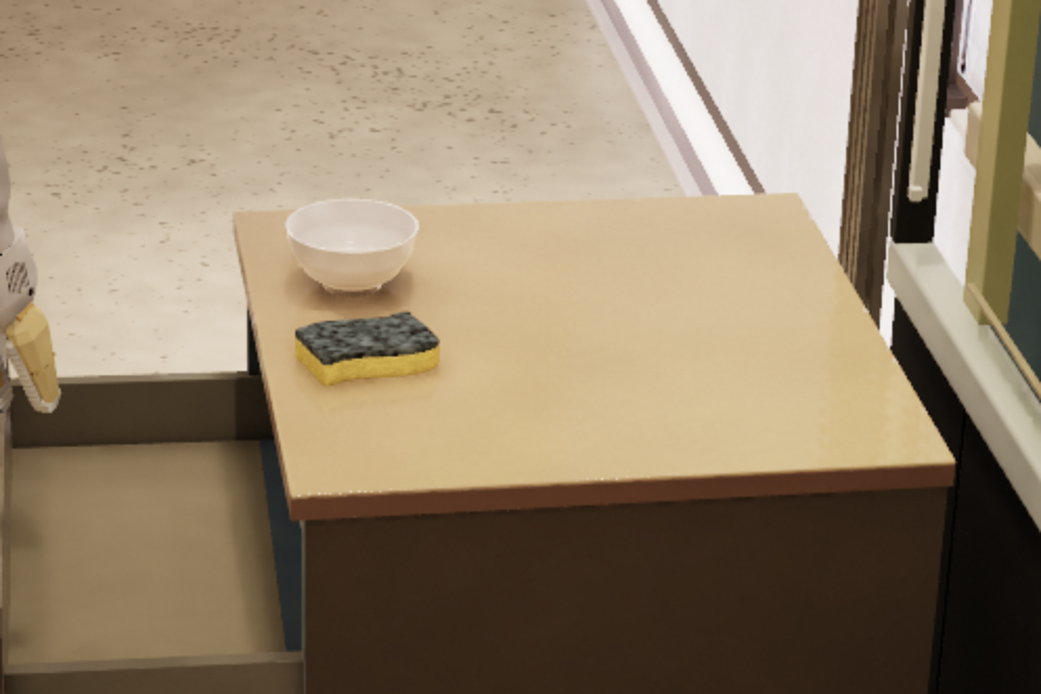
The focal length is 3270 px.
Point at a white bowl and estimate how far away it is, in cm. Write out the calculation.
Pixel: (365, 235)
Edge pixels: (291, 248), (412, 248)
Size in pixels = 412 - 291 = 121 px
True size ~ 11.0 cm
Depth = focal length * true size / size in pixels = 3270 * 11.0 / 121 = 297.3 cm
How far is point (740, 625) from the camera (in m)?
2.831
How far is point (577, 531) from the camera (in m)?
2.756
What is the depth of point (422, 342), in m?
2.886
